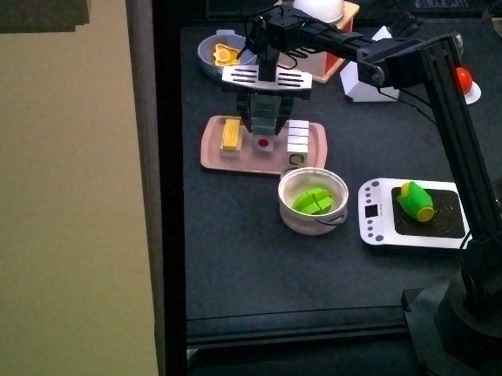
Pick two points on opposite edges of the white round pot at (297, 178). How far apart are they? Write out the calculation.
Real size ≈ 11.0 cm
Opposite edges: (278, 199), (346, 202)
Size in the image = √((346 - 278)² + (202 - 199)²) = 68 px
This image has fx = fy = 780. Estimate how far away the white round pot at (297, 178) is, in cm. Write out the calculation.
Depth = focal length × real size / size in the image = 780 × 11.0 / 68 = 126.2 cm
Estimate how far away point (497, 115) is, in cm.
153.7
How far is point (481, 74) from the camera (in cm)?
163.9
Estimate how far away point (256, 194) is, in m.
1.337
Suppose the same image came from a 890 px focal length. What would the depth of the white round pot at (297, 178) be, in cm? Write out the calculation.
Depth = focal length × real size / size in the image = 890 × 11.0 / 68 = 144.0 cm
